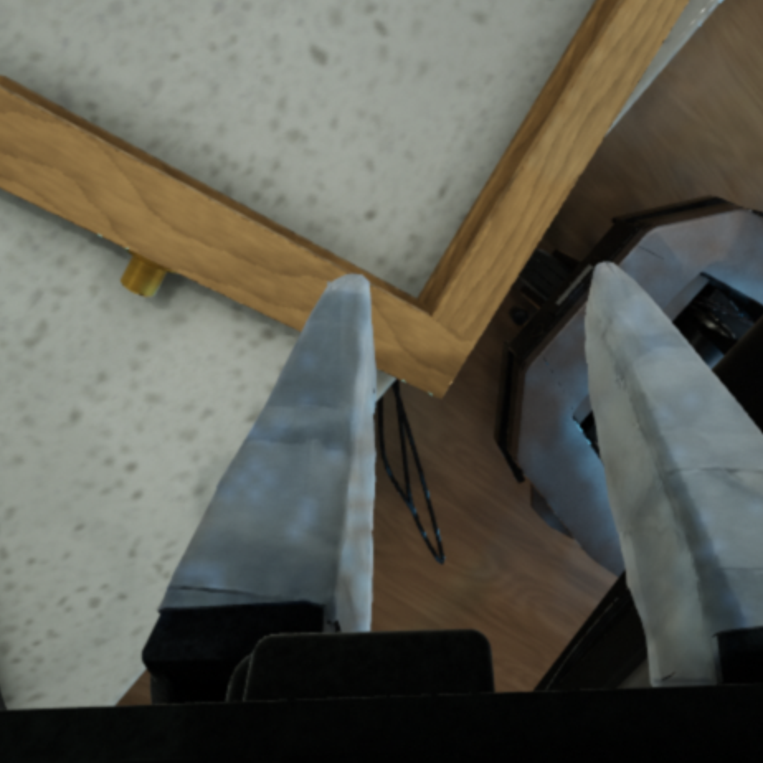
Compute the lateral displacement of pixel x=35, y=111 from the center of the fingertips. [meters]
left by 0.083
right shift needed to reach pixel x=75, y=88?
no
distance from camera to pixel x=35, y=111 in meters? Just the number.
0.130
